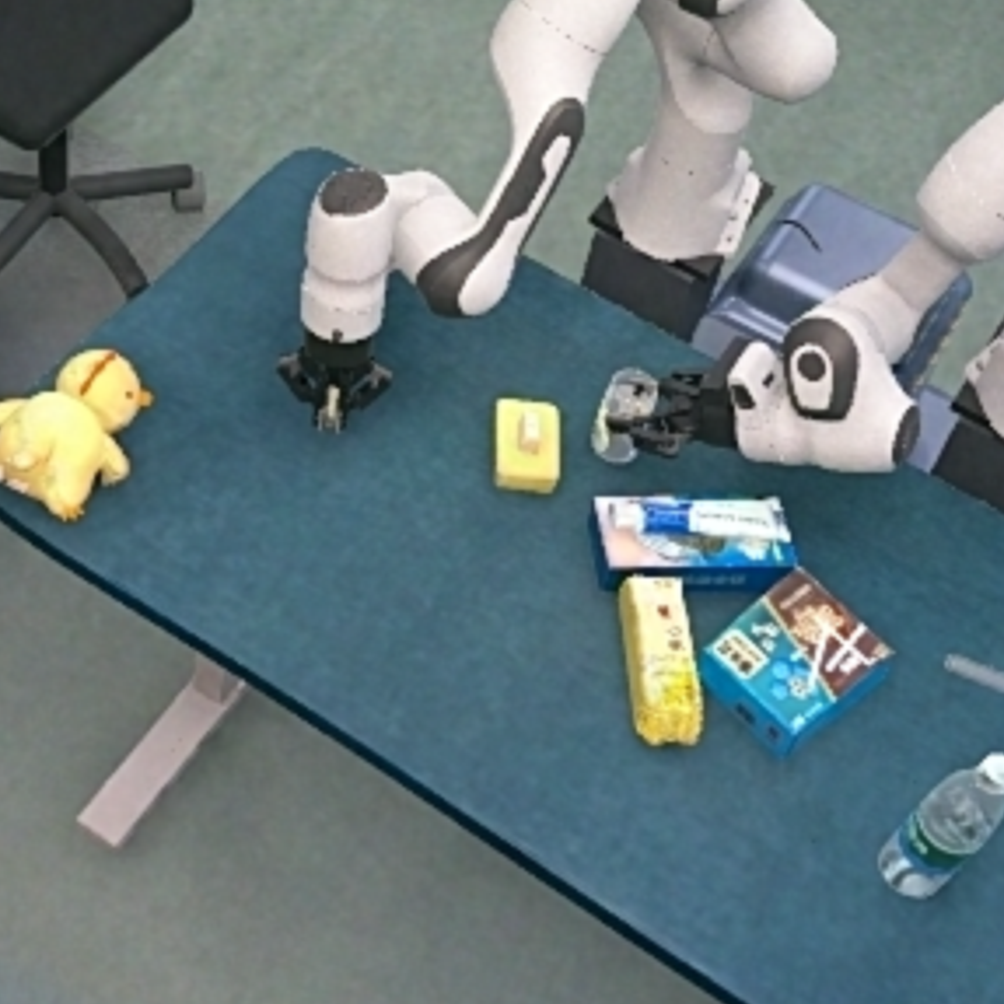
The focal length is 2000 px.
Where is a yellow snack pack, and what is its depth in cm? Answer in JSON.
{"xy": [669, 673], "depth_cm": 209.5}
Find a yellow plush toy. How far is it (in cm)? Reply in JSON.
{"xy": [92, 390], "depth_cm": 225.5}
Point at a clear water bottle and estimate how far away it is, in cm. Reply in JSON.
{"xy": [942, 841], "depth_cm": 190.4}
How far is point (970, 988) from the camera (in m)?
1.94
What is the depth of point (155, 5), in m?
3.21
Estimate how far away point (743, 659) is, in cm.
210.9
